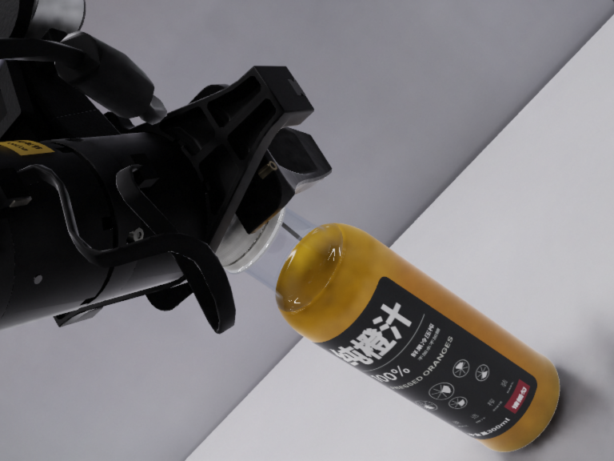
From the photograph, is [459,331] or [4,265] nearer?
[4,265]

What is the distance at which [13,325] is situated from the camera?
0.293 meters

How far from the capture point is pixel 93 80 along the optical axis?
0.789ft

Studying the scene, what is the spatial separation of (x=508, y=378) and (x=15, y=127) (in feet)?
0.795

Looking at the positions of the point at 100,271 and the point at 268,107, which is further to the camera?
the point at 268,107

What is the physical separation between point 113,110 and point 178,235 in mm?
39

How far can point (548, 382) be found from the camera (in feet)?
1.478

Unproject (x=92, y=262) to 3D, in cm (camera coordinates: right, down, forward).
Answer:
(-5.7, 0.8, 25.5)

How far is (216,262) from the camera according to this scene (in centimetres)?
26.5

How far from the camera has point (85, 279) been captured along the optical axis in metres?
0.301

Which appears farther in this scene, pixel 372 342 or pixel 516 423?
pixel 516 423

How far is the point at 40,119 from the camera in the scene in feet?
1.073

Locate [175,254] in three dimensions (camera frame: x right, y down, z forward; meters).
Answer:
(-0.041, 0.008, 0.303)

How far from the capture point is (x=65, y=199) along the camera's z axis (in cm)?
26.3

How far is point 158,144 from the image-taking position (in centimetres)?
34.1

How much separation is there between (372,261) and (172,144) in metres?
0.102

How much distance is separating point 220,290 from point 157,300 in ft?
0.424
